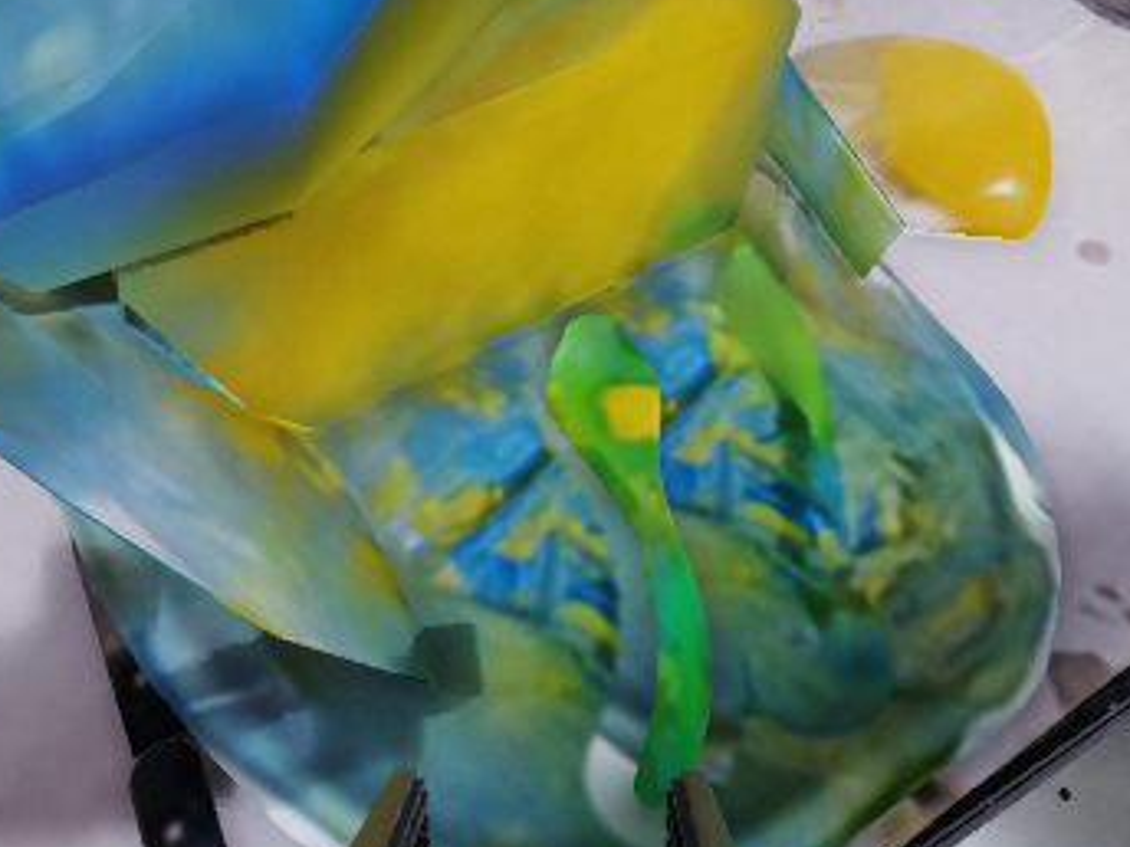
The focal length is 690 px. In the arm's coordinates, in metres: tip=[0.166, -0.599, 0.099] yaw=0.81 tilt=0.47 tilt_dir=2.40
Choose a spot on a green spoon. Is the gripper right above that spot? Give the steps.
Green spoon: at (615, 402)
Going straight down, the gripper lands at: (564, 772)
Error right in the picture ≈ 0.018 m
Error up in the picture ≈ 0.129 m
Picture right, in the arm's axes = (cos(yaw), sin(yaw)) = (cos(0.81), sin(0.81)) = (0.689, 0.724)
Picture up, in the arm's axes = (-sin(yaw), cos(yaw)) = (-0.724, 0.689)
Move = error right × picture right + error up × picture up = 0.018 × (0.689, 0.724) + 0.129 × (-0.724, 0.689) = (-0.081, 0.102) m
Target = tip + move = (0.166, -0.599) + (-0.081, 0.102) = (0.085, -0.497) m
Distance to move = √((-0.081)² + 0.102²) = 0.130 m
Lined up (within 0.02 m)? 0.130 ≥ 0.02, so no
